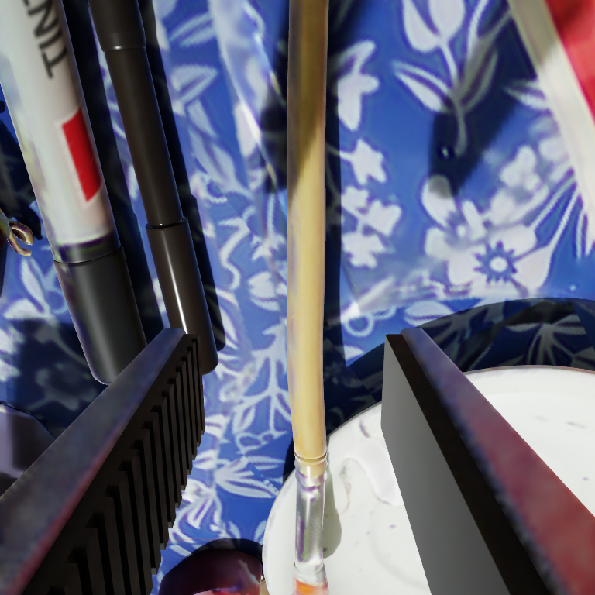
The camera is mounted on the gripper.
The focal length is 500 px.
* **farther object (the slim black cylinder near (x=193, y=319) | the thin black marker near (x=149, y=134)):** the slim black cylinder
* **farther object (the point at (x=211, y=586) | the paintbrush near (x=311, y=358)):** the point at (x=211, y=586)
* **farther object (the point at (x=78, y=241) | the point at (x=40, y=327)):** the point at (x=40, y=327)
